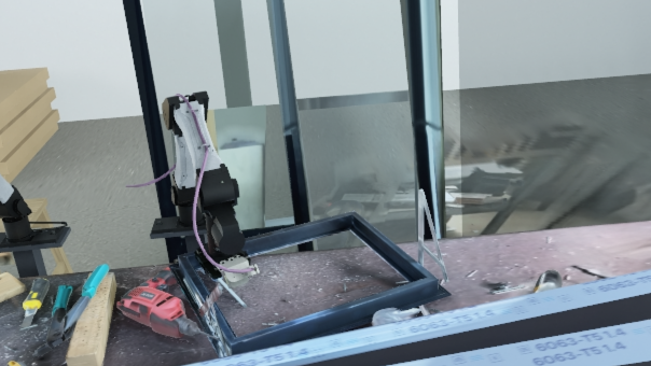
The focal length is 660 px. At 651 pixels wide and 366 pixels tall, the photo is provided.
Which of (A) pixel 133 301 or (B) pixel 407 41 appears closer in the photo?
(A) pixel 133 301

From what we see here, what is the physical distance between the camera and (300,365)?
1156 millimetres

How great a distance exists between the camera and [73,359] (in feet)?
4.083

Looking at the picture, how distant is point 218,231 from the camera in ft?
4.433

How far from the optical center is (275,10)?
7.965 feet

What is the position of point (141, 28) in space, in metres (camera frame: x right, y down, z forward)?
(-0.672, -0.565, 2.396)

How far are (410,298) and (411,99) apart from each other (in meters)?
1.248

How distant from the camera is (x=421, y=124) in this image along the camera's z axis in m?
2.521

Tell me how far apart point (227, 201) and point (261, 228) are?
116.9 cm

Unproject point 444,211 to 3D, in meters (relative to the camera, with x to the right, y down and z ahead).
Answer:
(0.471, 0.113, 2.599)

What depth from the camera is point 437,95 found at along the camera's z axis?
98.57 inches

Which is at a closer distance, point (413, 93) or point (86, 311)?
point (86, 311)

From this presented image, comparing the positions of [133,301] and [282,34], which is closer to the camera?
[133,301]

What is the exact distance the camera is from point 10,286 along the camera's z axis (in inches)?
60.80

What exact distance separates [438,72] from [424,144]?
27.9 centimetres

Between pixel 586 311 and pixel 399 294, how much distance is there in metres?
0.367

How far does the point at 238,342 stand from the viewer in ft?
4.041
